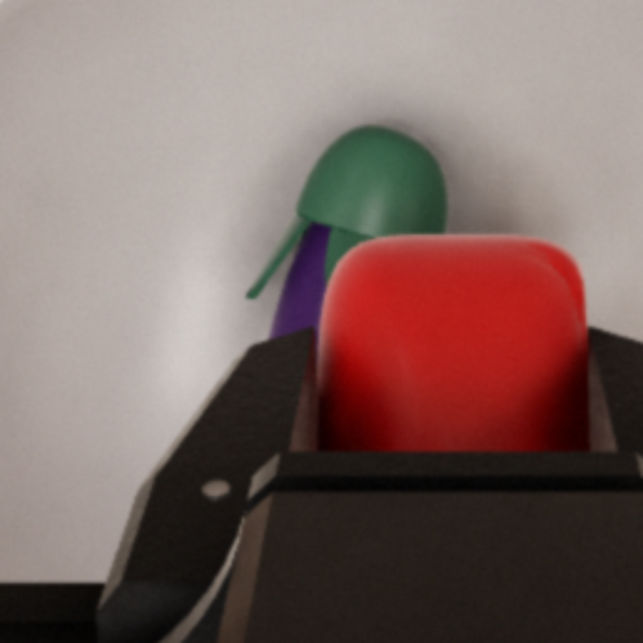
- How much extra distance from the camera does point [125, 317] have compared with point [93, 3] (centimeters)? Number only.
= 3.6
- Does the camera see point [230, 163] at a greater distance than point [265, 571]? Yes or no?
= Yes
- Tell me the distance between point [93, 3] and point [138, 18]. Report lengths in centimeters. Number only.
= 1.0
